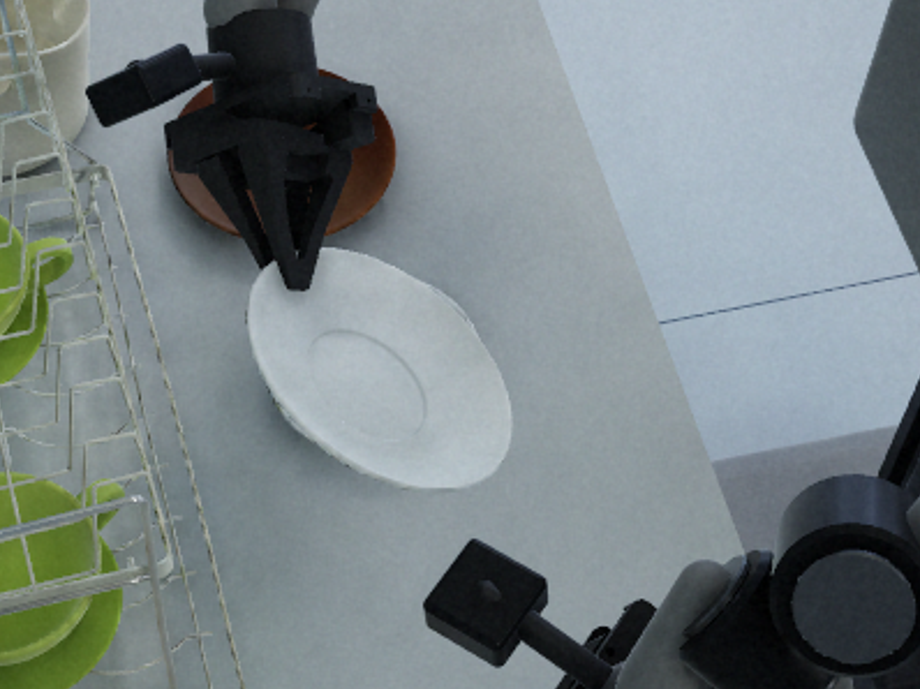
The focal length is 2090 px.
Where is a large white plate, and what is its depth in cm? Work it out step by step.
Pixel: (380, 354)
Endpoints: (270, 262), (486, 478)
Apparent size = sqrt((486 - 270)^2 + (478 - 262)^2) = 305 px
Real size: about 15.7 cm
Depth = focal length * real size / apparent size = 2090 * 15.7 / 305 = 107.6 cm
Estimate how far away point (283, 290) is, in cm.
108.2
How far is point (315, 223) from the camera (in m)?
1.095
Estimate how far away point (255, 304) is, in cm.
105.1
